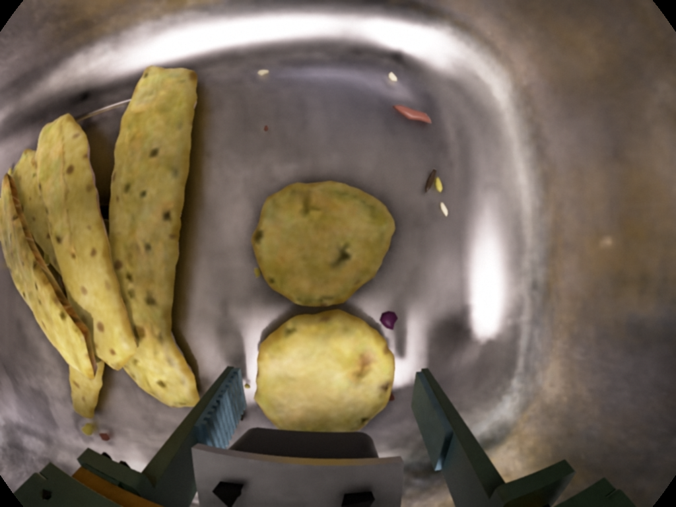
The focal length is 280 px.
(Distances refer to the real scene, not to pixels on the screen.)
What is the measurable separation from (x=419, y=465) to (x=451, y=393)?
5.6 cm

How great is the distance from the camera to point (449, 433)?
0.256 feet

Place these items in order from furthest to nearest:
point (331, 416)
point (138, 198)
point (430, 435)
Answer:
point (331, 416), point (138, 198), point (430, 435)

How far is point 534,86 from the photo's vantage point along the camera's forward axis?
11.2cm

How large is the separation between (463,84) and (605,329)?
166mm

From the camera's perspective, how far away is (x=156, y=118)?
0.374ft

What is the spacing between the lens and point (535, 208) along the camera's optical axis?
13.7 cm

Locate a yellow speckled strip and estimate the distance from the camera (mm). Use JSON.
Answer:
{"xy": [148, 300], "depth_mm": 120}

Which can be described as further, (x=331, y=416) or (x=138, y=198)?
(x=331, y=416)

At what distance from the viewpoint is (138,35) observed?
9.8 cm

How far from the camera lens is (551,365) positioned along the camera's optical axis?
0.128 m

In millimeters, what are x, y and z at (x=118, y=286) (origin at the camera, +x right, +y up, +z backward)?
(-115, -17, -114)

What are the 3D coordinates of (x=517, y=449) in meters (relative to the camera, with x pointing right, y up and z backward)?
(0.114, -0.124, -0.119)

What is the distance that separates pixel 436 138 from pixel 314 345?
0.451 feet

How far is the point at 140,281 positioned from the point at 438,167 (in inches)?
7.07

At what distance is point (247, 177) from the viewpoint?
0.449 ft

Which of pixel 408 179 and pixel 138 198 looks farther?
pixel 408 179

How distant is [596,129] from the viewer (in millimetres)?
86
